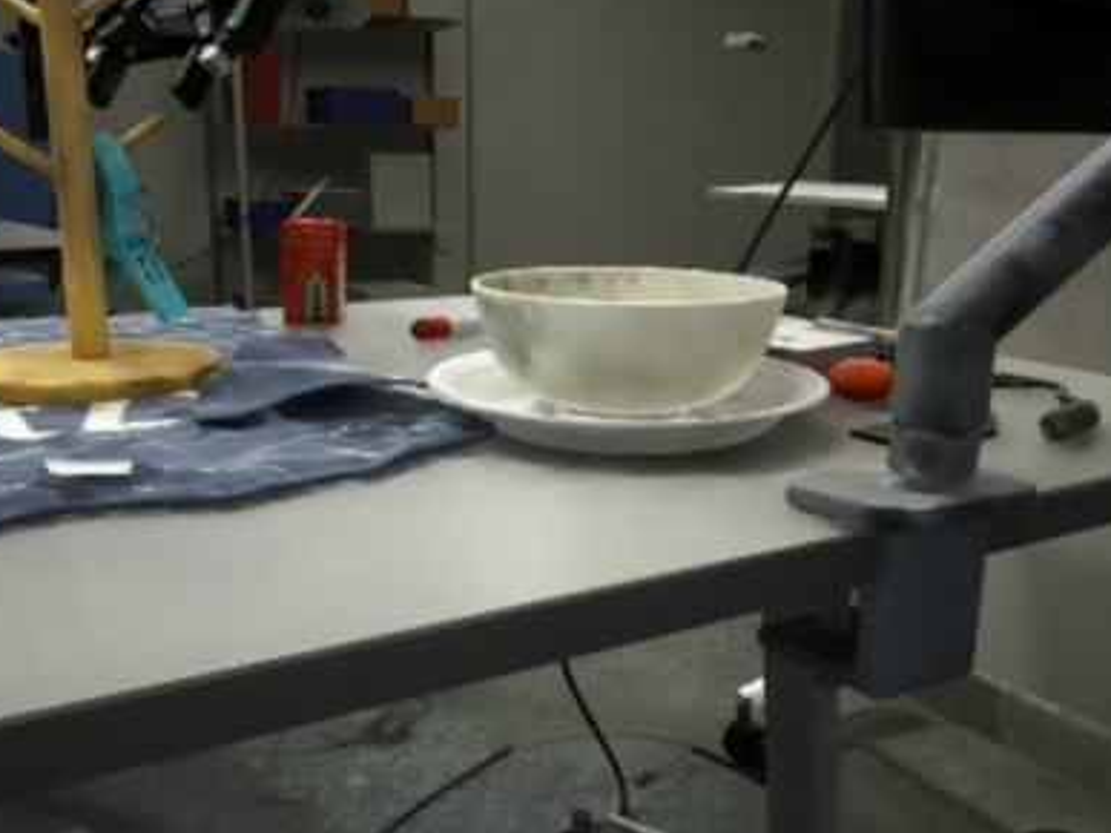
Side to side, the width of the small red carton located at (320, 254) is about 5.3 centimeters.
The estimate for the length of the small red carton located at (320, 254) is 8.6 centimeters.
